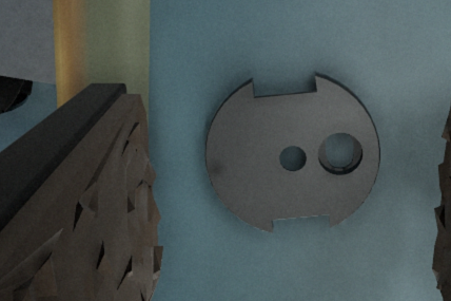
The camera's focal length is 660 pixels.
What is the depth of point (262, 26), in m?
0.087
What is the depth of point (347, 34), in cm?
8.8
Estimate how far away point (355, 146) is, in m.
0.094
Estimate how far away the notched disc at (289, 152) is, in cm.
9.1
